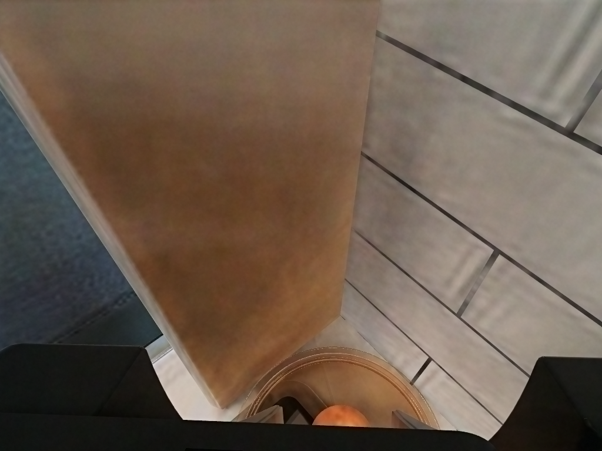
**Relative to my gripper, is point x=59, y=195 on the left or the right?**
Left.

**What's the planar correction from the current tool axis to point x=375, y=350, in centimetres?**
Right: 1.9 centimetres / down: 1.5 centimetres.

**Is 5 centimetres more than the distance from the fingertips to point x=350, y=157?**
No.

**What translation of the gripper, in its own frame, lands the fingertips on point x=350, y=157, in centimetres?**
Right: 0.1 centimetres / up: 9.2 centimetres / forward: 1.5 centimetres.

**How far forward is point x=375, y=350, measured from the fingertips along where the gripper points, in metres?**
~0.052 metres.

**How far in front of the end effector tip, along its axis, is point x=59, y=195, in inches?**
~5.7 inches.

